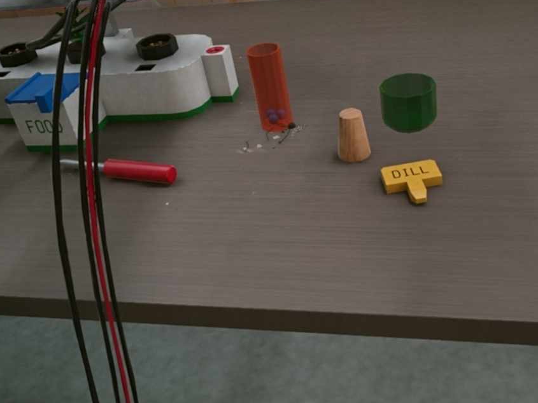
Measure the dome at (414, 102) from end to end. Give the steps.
Actual span ≈ 5.8 cm
Endpoints: (380, 104), (436, 101)
Span in pixels = sqrt((436 - 380)^2 + (104 - 101)^2) = 56 px
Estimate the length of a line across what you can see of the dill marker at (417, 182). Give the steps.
Actual span ≈ 5.3 cm
Endpoints: (385, 188), (441, 178)
Span in pixels = sqrt((441 - 385)^2 + (188 - 178)^2) = 57 px
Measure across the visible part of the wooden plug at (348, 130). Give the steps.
Actual span ≈ 5.4 cm
Endpoints: (344, 109), (356, 162)
Span in pixels = sqrt((356 - 344)^2 + (162 - 109)^2) = 54 px
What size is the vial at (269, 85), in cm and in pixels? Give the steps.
Actual span ≈ 9.8 cm
Endpoints: (261, 43), (279, 131)
Span in pixels = sqrt((279 - 261)^2 + (131 - 43)^2) = 90 px
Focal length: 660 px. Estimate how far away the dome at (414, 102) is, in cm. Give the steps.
Distance from the camera = focal length * actual span / span in pixels = 660 * 5.8 / 56 = 68.4 cm
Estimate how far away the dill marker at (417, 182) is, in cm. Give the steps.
Distance from the camera = focal length * actual span / span in pixels = 660 * 5.3 / 57 = 61.4 cm
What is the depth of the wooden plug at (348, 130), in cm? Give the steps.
Distance from the camera = focal length * actual span / span in pixels = 660 * 5.4 / 54 = 66.0 cm
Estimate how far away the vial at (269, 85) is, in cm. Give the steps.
Distance from the camera = focal length * actual span / span in pixels = 660 * 9.8 / 90 = 71.9 cm
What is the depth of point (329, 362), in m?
1.408
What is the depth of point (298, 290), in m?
0.521
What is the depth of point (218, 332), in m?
1.526
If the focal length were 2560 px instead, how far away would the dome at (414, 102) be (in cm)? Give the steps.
Distance from the camera = focal length * actual span / span in pixels = 2560 * 5.8 / 56 = 265.1 cm
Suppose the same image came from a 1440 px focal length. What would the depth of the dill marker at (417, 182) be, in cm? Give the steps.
Distance from the camera = focal length * actual span / span in pixels = 1440 * 5.3 / 57 = 133.9 cm
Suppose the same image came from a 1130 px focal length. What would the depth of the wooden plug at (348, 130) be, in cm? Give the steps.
Distance from the camera = focal length * actual span / span in pixels = 1130 * 5.4 / 54 = 113.0 cm
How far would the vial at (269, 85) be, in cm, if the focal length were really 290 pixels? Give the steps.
Distance from the camera = focal length * actual span / span in pixels = 290 * 9.8 / 90 = 31.6 cm
